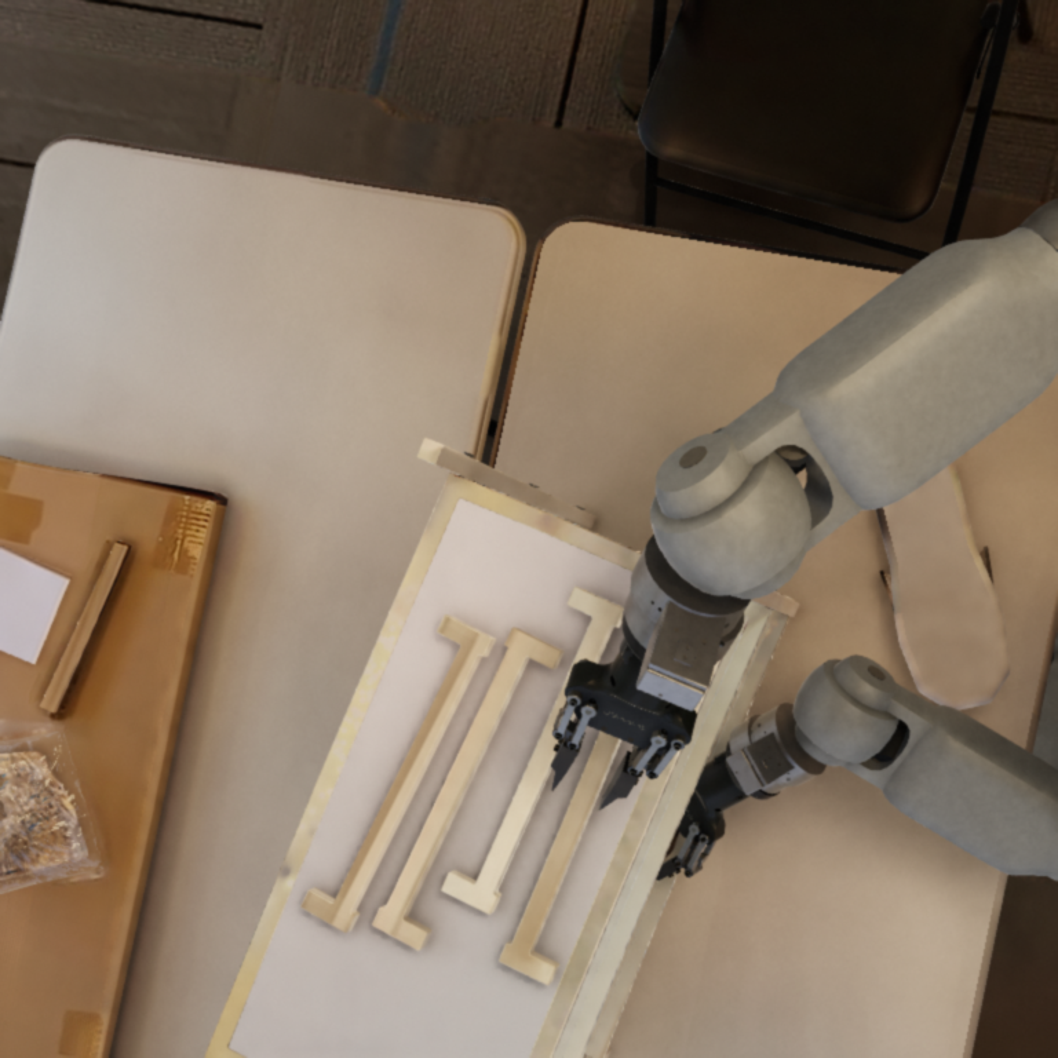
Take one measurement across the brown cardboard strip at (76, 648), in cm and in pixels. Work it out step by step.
Real span ≈ 20.4 cm
Edges: (48, 709), (125, 542)
Apparent span = √((125 − 48)² + (709 − 542)²) = 184 px
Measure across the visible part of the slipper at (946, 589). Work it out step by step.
Real span ≈ 10.5 cm
Edges: (891, 605), (993, 577)
Apparent span = √((993 − 891)² + (605 − 577)²) = 106 px
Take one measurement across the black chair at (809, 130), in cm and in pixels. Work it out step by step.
Real span ≈ 44.0 cm
Edges: (638, 130), (986, 130)
Apparent span = 986 − 638 = 348 px
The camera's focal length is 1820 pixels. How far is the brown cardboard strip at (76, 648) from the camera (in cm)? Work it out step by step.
Depth = focal length × real span ÷ apparent span = 1820 × 20.4 ÷ 184 = 201.8 cm
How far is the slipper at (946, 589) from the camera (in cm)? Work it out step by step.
Depth = focal length × real span ÷ apparent span = 1820 × 10.5 ÷ 106 = 180.3 cm
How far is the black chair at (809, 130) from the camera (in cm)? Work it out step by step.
Depth = focal length × real span ÷ apparent span = 1820 × 44.0 ÷ 348 = 230.1 cm
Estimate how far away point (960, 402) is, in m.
1.088
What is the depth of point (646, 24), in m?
2.802
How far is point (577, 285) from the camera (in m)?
2.015
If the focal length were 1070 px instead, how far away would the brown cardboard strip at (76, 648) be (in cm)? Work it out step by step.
Depth = focal length × real span ÷ apparent span = 1070 × 20.4 ÷ 184 = 118.6 cm
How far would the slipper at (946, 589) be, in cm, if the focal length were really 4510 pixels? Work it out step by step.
Depth = focal length × real span ÷ apparent span = 4510 × 10.5 ÷ 106 = 446.7 cm
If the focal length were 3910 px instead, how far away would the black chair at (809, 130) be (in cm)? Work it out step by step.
Depth = focal length × real span ÷ apparent span = 3910 × 44.0 ÷ 348 = 494.4 cm
